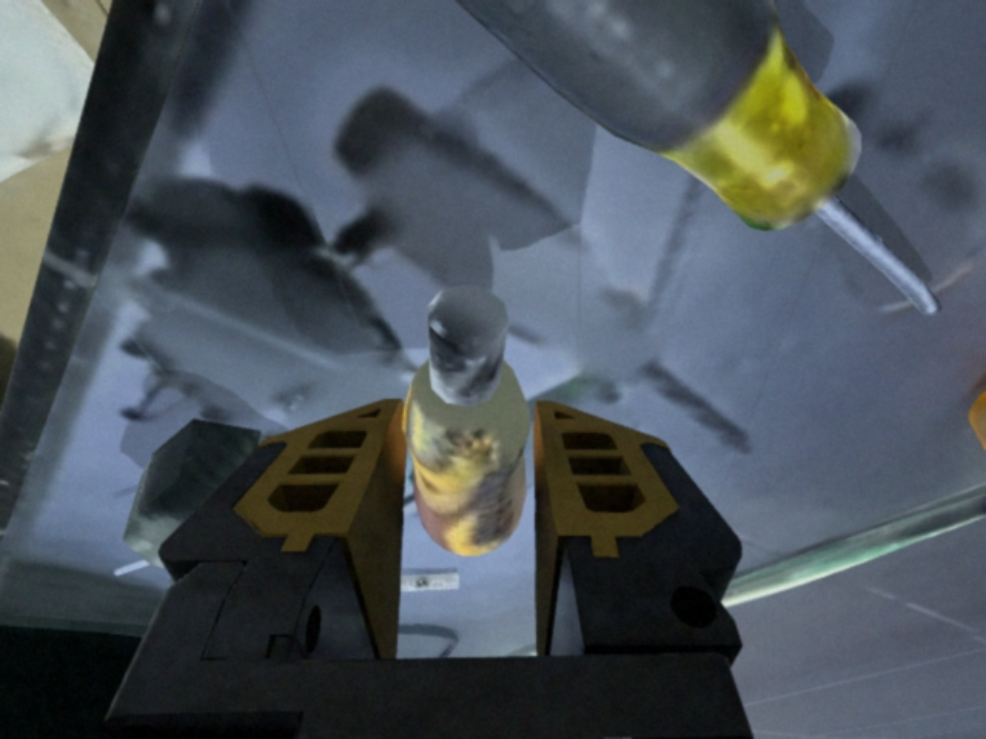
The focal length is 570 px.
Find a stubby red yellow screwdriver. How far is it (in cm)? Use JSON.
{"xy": [475, 439], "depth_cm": 10.8}
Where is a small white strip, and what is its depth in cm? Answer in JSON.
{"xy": [441, 581], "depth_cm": 32.6}
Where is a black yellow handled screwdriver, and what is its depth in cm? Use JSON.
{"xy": [706, 117], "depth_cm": 10.2}
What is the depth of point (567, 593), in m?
0.082
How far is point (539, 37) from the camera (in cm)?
9.0
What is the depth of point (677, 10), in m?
0.086
